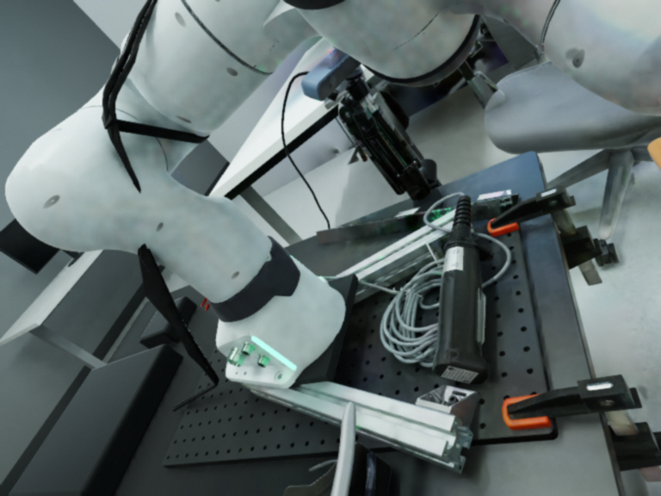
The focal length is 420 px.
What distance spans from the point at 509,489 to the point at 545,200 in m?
0.329

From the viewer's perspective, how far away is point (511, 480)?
0.376m

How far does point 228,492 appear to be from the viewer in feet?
1.894

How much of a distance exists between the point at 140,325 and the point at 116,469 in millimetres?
555

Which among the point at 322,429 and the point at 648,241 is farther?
the point at 648,241

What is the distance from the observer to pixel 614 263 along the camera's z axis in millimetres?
1228

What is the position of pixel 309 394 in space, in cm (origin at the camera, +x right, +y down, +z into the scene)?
(-2.7, 19.1, 55.0)

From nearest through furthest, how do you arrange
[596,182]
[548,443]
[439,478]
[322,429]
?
[548,443]
[439,478]
[322,429]
[596,182]

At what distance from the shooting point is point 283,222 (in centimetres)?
177.4

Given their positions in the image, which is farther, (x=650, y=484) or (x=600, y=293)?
(x=600, y=293)

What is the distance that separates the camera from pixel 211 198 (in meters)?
0.478

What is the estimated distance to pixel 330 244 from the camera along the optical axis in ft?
2.866

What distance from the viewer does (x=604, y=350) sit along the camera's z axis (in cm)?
110.6

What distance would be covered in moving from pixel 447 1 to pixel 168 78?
226 millimetres

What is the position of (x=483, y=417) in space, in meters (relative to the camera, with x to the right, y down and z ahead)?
(0.151, 0.167, 0.417)

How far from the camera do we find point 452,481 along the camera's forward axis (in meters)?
0.407

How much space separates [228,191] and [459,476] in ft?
4.480
